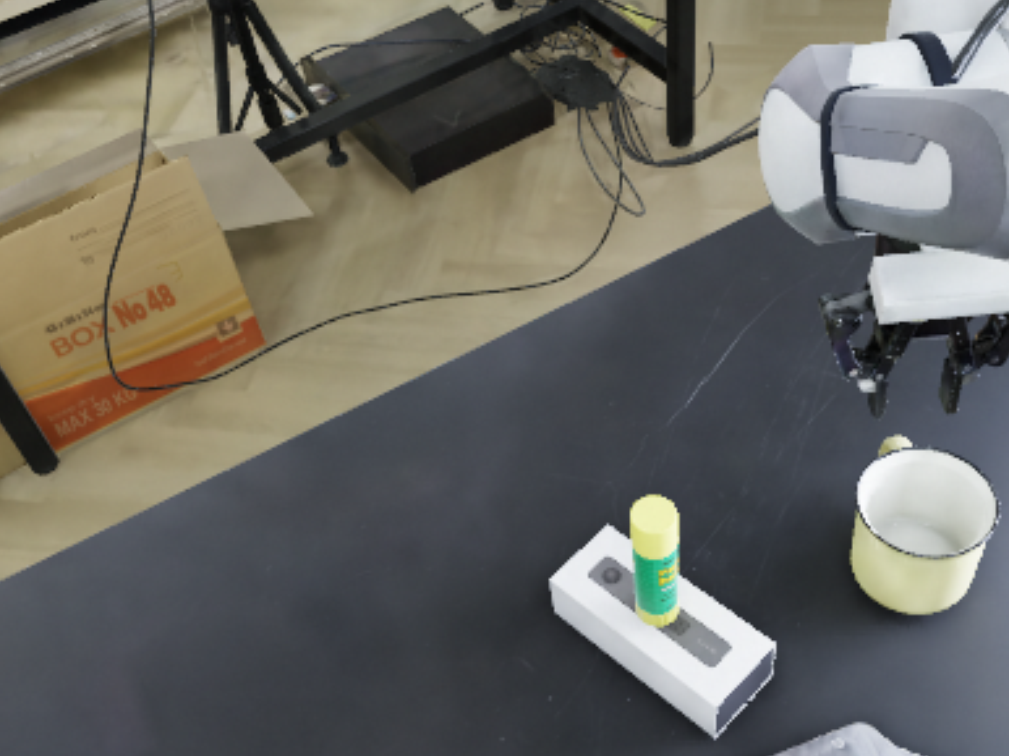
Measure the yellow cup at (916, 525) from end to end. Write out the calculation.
Physical size ~ 12.0 cm
Endpoints: (879, 604), (951, 452)
Apparent size = sqrt((951 - 879)**2 + (604 - 452)**2) = 168 px
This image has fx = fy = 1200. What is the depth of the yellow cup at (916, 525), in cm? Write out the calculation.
Depth = focal length * physical size / apparent size = 1200 * 12.0 / 168 = 85.7 cm
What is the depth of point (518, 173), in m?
2.41
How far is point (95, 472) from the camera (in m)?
2.02
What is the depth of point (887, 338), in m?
0.82
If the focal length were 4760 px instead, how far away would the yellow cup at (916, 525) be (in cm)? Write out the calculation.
Depth = focal length * physical size / apparent size = 4760 * 12.0 / 168 = 340.0 cm
